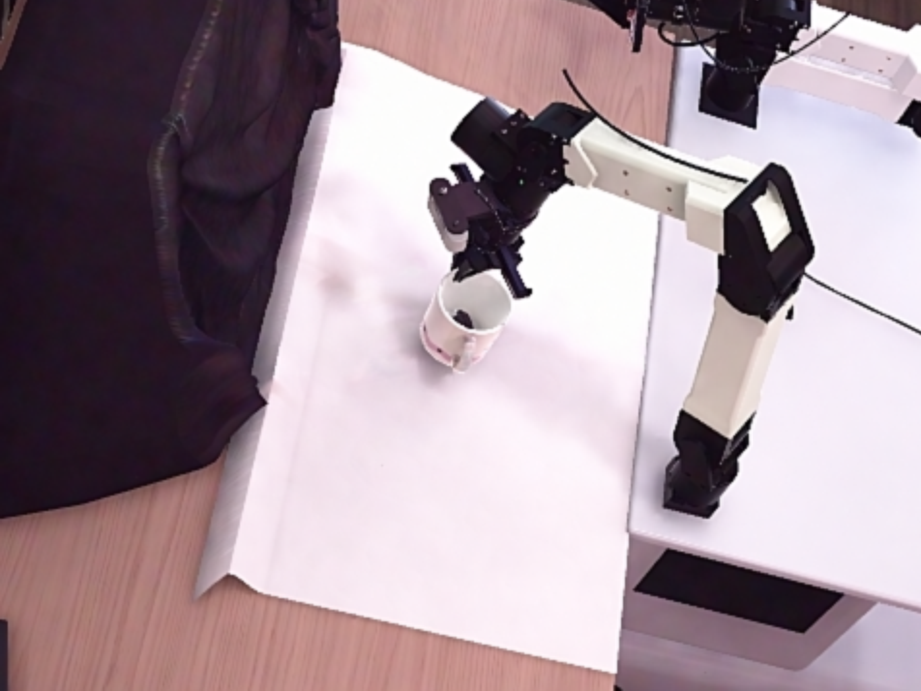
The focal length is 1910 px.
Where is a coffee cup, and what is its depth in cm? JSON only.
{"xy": [496, 299], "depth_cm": 208.7}
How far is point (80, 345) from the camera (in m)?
1.718
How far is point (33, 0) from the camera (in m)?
1.656
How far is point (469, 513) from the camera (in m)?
2.021
